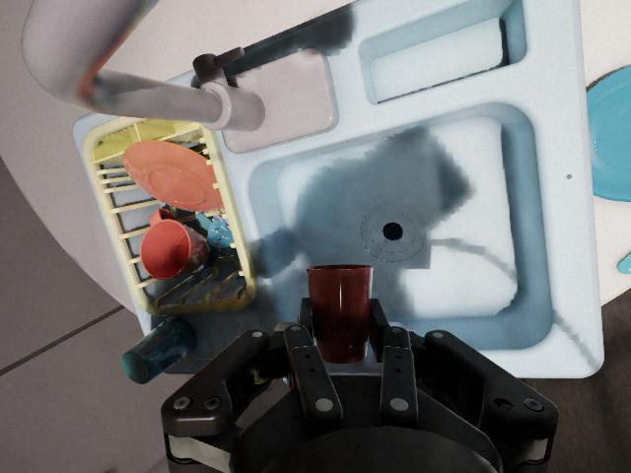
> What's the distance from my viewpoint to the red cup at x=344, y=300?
18.2 cm
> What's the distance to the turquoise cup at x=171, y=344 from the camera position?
29.2 cm
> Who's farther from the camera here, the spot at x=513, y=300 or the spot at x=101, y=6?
the spot at x=513, y=300
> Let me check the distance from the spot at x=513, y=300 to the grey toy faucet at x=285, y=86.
24.2 cm
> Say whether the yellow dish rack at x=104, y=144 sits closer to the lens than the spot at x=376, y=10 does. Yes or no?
no
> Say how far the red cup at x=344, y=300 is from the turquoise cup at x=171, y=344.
19.1 cm
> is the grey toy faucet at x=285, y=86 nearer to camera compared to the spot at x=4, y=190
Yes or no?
yes
